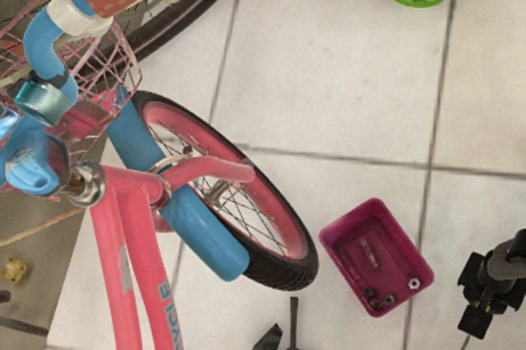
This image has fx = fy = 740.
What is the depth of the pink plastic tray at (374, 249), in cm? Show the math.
Actual size: about 19.0 cm
Opposite edges: (347, 213), (405, 300)
Size in the image = sqrt((405 - 347)^2 + (300 - 213)^2) = 105 px
Depth = focal length * actual size / size in the image = 740 * 19.0 / 105 = 133.9 cm
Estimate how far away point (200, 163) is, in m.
0.994
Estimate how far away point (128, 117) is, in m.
1.043
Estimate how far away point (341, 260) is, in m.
1.371
